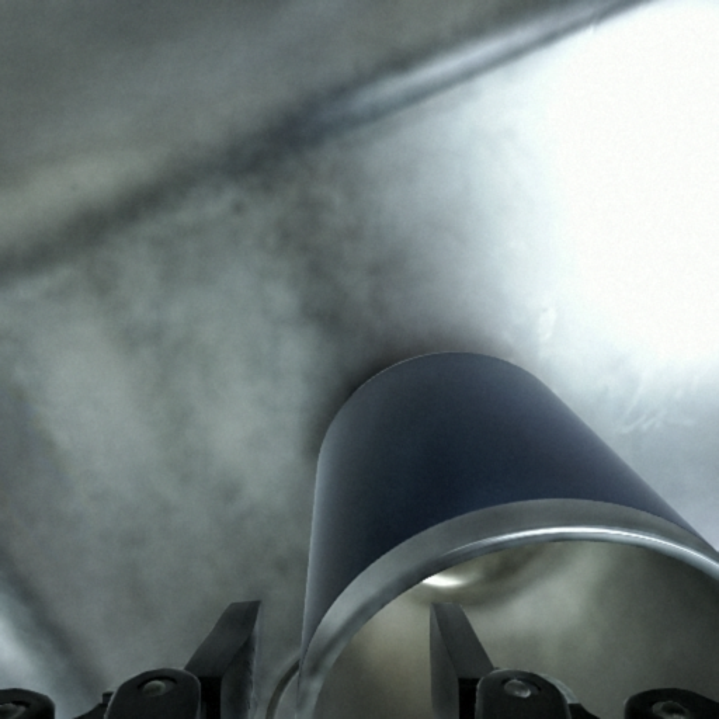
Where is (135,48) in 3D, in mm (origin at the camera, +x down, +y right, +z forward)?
(-61, -44, 104)

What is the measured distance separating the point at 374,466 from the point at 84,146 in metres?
0.107

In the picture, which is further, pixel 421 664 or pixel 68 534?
pixel 68 534

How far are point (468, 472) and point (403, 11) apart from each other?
0.111 meters

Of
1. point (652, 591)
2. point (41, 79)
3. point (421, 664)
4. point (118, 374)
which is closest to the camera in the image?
point (41, 79)

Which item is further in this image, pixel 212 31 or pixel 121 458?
pixel 121 458

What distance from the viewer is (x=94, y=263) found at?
0.167 meters

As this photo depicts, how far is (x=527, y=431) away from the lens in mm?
113

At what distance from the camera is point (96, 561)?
0.197 metres

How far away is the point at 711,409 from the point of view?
0.185 meters

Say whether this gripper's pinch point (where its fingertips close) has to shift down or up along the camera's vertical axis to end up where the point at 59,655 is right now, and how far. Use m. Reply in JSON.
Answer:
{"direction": "down", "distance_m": 0.049}

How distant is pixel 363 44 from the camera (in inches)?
5.34

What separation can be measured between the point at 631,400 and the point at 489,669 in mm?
127

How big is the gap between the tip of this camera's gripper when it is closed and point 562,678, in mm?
68

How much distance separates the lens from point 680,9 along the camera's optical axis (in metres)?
0.150

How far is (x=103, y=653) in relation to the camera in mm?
208

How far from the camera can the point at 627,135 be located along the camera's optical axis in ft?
0.523

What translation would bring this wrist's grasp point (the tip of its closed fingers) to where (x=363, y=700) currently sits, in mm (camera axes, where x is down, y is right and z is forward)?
(20, 4, 13)

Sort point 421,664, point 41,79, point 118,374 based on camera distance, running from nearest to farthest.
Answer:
point 41,79
point 421,664
point 118,374

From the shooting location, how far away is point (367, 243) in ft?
0.548

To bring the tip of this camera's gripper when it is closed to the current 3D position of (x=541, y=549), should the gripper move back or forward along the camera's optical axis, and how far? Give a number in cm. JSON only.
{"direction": "forward", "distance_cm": 6.0}

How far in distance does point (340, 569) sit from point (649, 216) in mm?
143

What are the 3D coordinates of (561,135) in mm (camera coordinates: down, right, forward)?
(-67, 60, 159)

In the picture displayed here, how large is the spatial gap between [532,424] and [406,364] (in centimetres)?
5.6

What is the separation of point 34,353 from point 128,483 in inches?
2.14

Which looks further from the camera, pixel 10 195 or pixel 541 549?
pixel 541 549

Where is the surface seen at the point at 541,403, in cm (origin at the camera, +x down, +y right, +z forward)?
(1.1, 4.6, 13.4)
